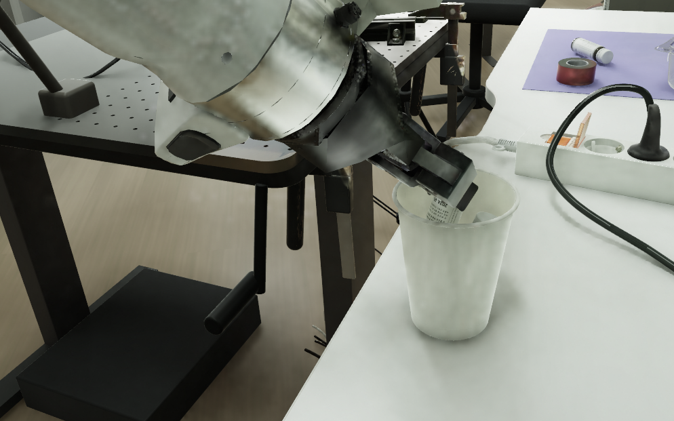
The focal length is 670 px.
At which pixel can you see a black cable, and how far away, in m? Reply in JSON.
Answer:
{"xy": [601, 222], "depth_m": 0.593}

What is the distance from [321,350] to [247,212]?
732mm

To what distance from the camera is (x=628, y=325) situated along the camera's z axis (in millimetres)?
502

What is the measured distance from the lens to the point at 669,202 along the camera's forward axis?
25.56 inches

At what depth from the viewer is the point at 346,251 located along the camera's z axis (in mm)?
847

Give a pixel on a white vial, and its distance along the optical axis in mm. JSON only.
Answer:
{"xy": [599, 55], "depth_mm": 1009}

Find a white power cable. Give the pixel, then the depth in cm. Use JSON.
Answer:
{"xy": [462, 141], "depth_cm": 77.7}

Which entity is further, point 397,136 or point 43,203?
point 43,203

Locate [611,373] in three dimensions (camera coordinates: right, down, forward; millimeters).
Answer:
(189, 112, 461)

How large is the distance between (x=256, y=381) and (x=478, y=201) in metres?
1.117

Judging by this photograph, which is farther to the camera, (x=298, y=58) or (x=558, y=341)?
(x=558, y=341)

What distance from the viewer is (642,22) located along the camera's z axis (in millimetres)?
1215

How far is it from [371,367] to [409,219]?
0.111 m

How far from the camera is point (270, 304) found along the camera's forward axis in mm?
1756

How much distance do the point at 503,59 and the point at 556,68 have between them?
3.52 inches

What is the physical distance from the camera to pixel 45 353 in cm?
149.9

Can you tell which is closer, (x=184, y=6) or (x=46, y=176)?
(x=184, y=6)

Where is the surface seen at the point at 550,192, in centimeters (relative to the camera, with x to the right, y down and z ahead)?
(21.9, -1.8, 68.5)

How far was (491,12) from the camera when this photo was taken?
7.494ft

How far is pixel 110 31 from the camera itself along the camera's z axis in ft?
0.879
